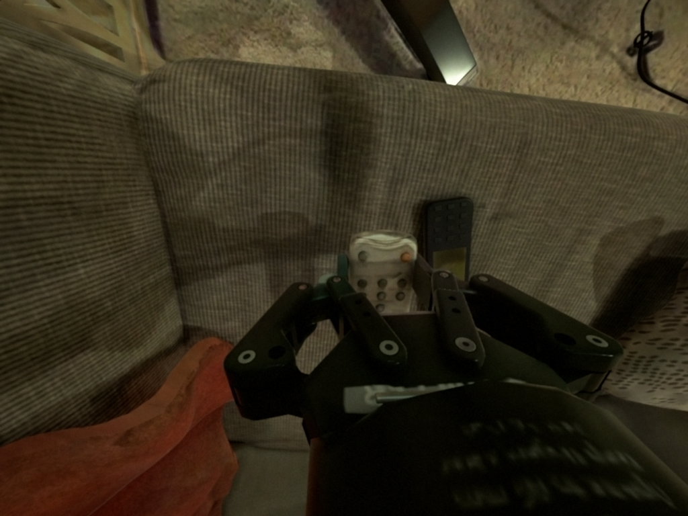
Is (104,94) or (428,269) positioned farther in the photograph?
(104,94)

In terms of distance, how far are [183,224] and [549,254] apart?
446 mm

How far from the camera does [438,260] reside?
269 millimetres

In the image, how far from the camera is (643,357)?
29.1 cm

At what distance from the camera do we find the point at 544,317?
92mm

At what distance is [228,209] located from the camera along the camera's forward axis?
0.852ft

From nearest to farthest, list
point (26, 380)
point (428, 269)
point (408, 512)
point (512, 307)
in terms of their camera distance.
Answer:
point (408, 512), point (512, 307), point (428, 269), point (26, 380)

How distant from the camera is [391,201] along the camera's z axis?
259 millimetres

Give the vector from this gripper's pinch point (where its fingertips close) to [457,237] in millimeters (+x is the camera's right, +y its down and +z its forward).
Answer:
(104, -26, 85)

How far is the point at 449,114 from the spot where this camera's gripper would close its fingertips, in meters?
0.178

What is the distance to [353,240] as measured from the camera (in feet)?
0.485

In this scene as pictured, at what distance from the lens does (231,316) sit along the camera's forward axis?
314 millimetres

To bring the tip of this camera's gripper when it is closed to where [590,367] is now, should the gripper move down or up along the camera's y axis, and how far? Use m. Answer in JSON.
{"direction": "down", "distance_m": 0.035}

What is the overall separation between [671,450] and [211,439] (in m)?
0.659

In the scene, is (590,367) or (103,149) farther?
(103,149)

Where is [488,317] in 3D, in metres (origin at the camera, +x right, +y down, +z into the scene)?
(0.081, 0.033, 0.127)

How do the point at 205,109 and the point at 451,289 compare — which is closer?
the point at 451,289

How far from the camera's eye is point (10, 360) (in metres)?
0.163

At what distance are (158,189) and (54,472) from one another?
24.2 cm

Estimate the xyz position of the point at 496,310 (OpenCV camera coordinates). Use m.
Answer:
(0.081, 0.028, 0.122)

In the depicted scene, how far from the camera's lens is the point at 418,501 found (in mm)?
31

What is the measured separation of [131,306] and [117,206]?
0.336 feet

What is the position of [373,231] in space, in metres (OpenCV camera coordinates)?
(0.020, -0.018, 0.152)

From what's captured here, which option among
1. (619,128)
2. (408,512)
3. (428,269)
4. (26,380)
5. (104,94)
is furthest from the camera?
(619,128)

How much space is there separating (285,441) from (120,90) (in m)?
0.541

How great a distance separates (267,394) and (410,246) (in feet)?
0.374

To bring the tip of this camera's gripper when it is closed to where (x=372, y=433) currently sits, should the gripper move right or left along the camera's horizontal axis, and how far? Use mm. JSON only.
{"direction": "left", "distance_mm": 20}
